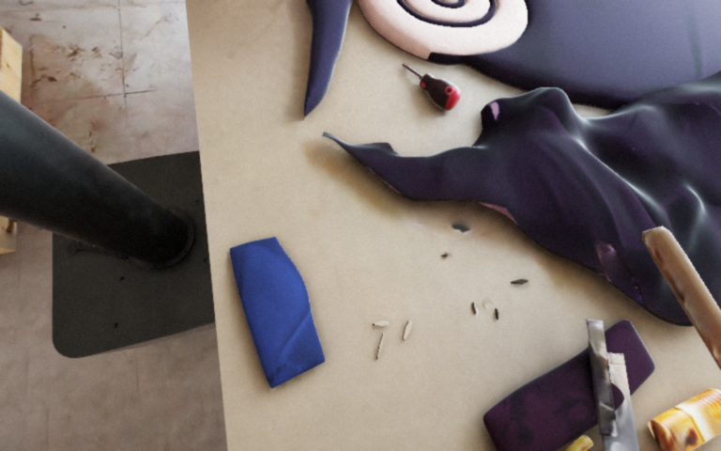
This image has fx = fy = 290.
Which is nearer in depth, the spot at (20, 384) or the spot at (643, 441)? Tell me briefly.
The spot at (643, 441).
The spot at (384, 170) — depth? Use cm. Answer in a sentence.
The depth is 35.5cm.
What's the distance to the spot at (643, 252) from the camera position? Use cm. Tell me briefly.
35.6cm from the camera.
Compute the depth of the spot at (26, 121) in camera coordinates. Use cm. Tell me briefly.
40.1cm, roughly.
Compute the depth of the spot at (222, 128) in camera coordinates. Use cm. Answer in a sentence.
The camera is 36.4cm from the spot at (222, 128).
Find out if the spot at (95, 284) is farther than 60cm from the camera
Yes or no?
yes
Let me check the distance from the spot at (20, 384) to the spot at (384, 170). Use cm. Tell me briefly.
roughly 158.5cm
